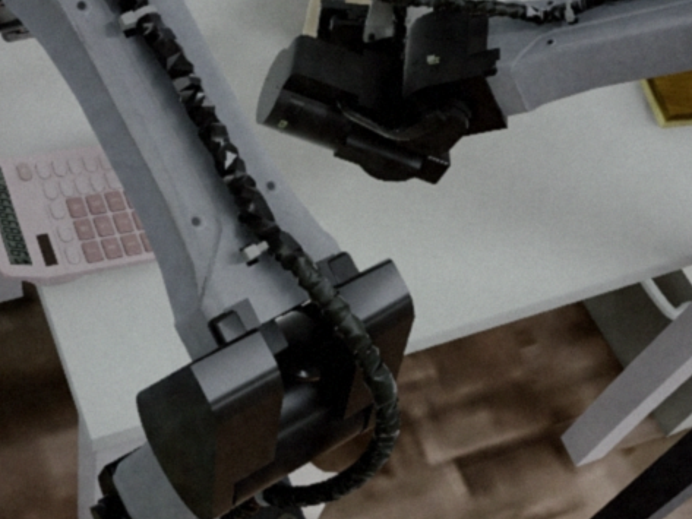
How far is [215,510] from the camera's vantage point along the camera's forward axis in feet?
1.580

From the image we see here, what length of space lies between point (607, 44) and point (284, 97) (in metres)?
0.215

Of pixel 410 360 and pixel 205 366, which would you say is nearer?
pixel 205 366

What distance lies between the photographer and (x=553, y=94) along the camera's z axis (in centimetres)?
78.0

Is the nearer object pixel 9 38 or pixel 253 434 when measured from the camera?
pixel 253 434

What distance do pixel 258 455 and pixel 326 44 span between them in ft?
1.374

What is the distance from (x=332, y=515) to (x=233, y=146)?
4.356 ft

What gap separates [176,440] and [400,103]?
402mm

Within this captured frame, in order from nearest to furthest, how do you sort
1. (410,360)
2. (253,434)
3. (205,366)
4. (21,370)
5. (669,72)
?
(205,366) → (253,434) → (669,72) → (21,370) → (410,360)

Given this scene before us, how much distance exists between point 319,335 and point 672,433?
1.460 m

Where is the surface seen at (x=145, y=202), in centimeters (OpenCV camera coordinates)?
(-7.7, -2.2, 45.1)

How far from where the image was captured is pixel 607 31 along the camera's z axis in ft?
2.423

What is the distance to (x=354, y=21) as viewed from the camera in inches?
35.39

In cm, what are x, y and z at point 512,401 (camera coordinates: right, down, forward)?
(25.6, 21.9, 183.8)

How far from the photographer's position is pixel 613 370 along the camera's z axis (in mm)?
1899

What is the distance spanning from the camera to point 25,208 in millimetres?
939

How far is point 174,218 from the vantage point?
1.423 ft

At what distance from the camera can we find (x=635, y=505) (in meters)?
1.407

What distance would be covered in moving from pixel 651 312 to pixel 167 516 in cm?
126.3

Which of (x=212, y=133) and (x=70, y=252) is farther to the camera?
(x=70, y=252)

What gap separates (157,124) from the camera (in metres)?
0.435

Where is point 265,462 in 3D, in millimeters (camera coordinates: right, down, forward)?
(-32, 82, 475)

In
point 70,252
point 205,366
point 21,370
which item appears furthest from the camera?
point 21,370
